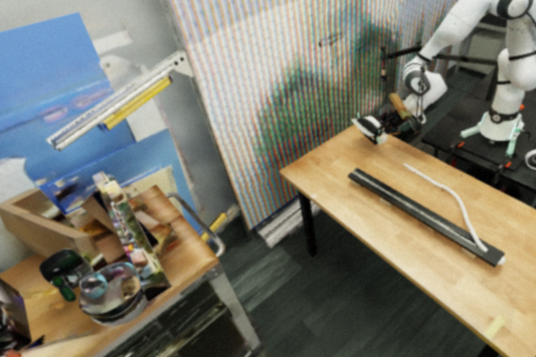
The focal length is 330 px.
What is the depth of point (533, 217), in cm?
131.2
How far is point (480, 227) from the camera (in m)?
1.307
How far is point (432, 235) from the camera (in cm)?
130.6
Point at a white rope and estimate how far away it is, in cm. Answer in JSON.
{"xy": [434, 183], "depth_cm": 148.4}
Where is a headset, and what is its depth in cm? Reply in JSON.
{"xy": [366, 125], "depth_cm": 162.8}
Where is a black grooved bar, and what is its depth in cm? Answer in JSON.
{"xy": [473, 251], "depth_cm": 117.7}
